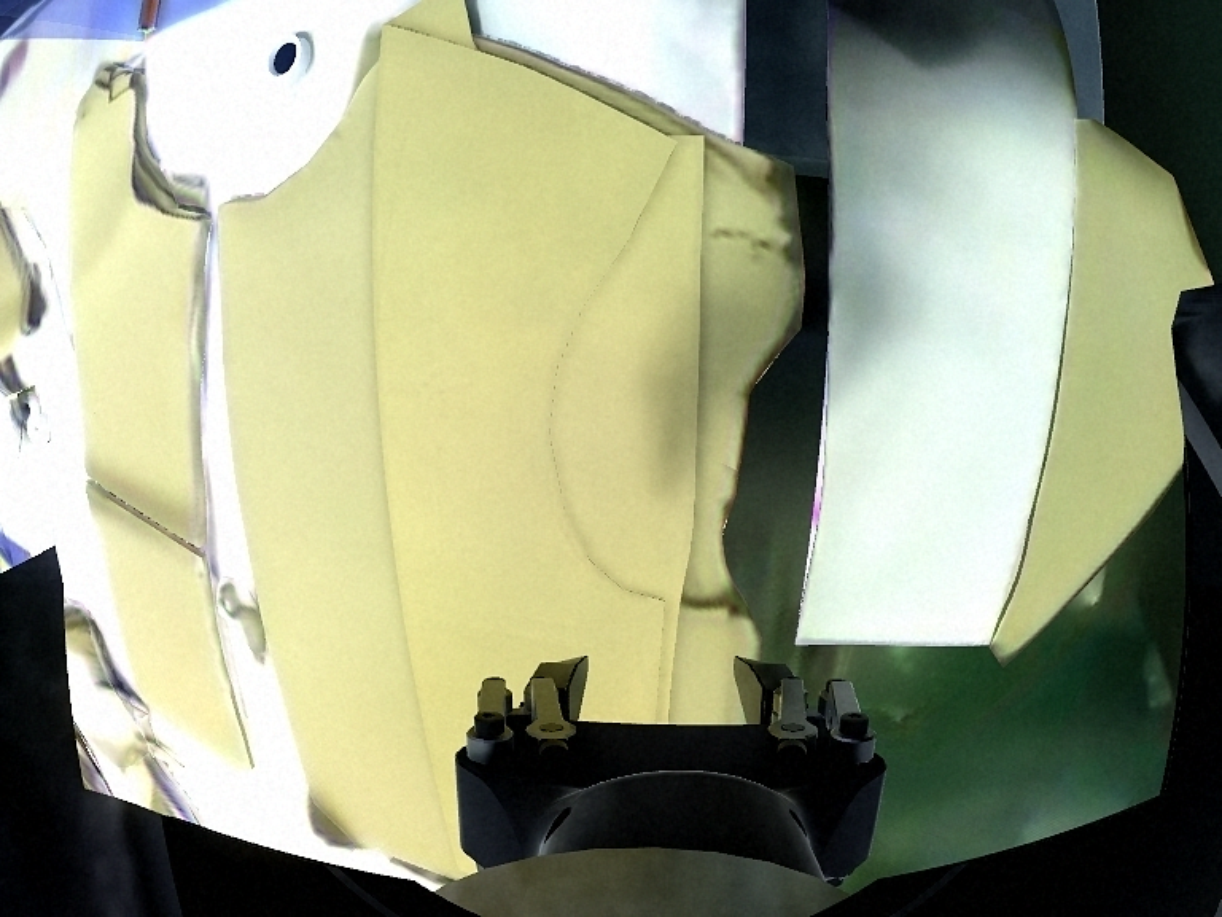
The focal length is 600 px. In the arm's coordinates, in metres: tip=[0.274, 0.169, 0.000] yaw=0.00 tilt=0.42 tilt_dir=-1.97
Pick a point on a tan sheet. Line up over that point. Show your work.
Tan sheet: at (1119, 400)
Spot straight below the gripper: (688, 554)
Offset right in the picture: about 0.312 m
Offset up in the picture: about 0.077 m
Picture right, in the arm's axes = (cos(yaw), sin(yaw)) = (cos(0.00), sin(0.00)) = (1.000, 0.000)
Picture up, in the arm's axes = (-sin(yaw), cos(yaw)) = (0.000, 1.000)
Move = offset right * picture right + offset up * picture up = 0.312 * (1.000, 0.000) + 0.077 * (0.000, 1.000) = (0.312, 0.077) m
New position = tip + move = (0.274, 0.169) + (0.312, 0.077) = (0.586, 0.246) m
Distance to move = sqrt(0.312^2 + 0.077^2) = 0.321 m
Lined up before moving (within 0.02 m)? 0.321 >= 0.02, so no
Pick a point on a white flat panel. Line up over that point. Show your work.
White flat panel: at (928, 535)
Spot straight below the gripper: (688, 554)
Offset right in the picture: about 0.165 m
Offset up in the picture: about -0.033 m, ignoring height (the point only appears above the landing spot because of the viewpoint)
Picture right, in the arm's axes = (cos(yaw), sin(yaw)) = (cos(0.00), sin(0.00)) = (1.000, 0.000)
Picture up, in the arm's axes = (-sin(yaw), cos(yaw)) = (0.000, 1.000)
Move = offset right * picture right + offset up * picture up = 0.165 * (1.000, 0.000) + (-0.033) * (0.000, 1.000) = (0.165, -0.033) m
New position = tip + move = (0.274, 0.169) + (0.165, -0.033) = (0.439, 0.136) m
Distance to move = sqrt(0.165^2 + (-0.033)^2) = 0.168 m
Lined up before moving (within 0.02 m)? 0.168 >= 0.02, so no
